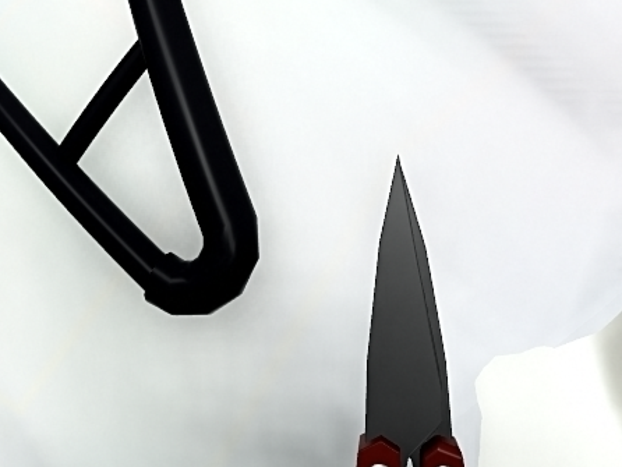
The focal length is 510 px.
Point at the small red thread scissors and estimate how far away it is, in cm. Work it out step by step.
Position in the image: (395, 331)
Edges: (358, 442), (457, 442)
Span in pixels = 457 − 358 = 99 px
Real span ≈ 1.6 cm
Depth = focal length × real span ÷ span in pixels = 510 × 1.6 ÷ 99 = 8.2 cm
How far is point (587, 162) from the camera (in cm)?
12.9
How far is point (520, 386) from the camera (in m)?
0.150
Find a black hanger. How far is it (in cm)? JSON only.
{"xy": [205, 279], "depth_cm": 10.4}
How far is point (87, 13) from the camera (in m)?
0.141
